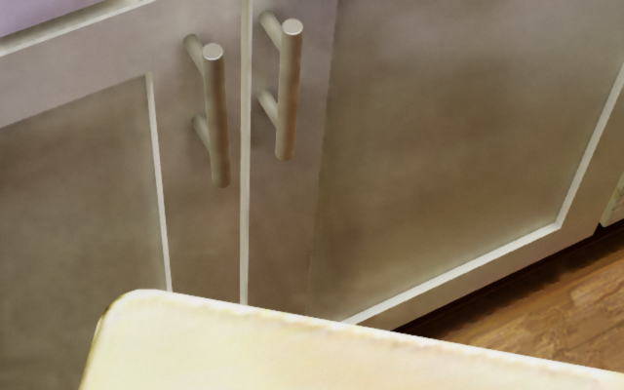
1. Give the depth of the spot at (590, 1) relative to the camera. Roughly is fine.
90 cm
2. Which one is less deep in the scene, the spot at (383, 76) or the spot at (404, 191)?
the spot at (383, 76)
3. Verify: the spot at (354, 36) has smaller depth from the camera than the spot at (433, 101). (Y/N)
Y
4. the camera and the spot at (232, 260) less than 200 cm apart? (Y/N)
Y
5. Less than 200 cm from the camera: is that where the spot at (28, 349) is? (Y/N)
Y
6. What is the distance between the spot at (354, 36) and the spot at (28, 349), measured point to point? Roughly is fine.
34 cm
